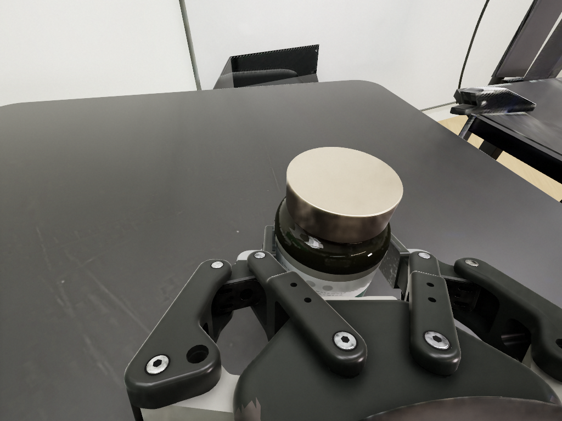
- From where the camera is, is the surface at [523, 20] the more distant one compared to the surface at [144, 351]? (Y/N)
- Y
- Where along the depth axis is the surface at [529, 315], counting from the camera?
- approximately 3.5 inches
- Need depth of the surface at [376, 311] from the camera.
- approximately 3.5 inches
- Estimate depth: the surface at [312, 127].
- approximately 15.7 inches
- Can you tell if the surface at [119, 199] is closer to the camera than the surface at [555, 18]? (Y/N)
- Y
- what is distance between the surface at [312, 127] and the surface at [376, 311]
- approximately 13.8 inches
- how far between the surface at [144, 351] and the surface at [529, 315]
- approximately 4.9 inches
